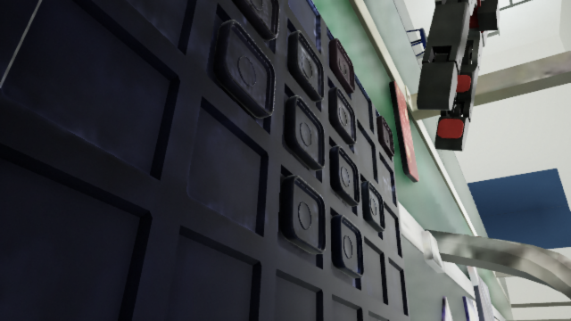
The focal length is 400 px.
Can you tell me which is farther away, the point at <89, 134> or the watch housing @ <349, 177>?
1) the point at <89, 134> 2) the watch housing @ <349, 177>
2)
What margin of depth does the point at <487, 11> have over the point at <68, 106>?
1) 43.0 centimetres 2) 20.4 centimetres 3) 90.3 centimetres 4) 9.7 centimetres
1)
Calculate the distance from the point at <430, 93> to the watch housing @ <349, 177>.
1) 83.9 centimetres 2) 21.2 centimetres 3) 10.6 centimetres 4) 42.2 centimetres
2)
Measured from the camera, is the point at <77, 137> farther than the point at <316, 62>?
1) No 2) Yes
1)
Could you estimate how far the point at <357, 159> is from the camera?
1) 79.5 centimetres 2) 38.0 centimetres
2)
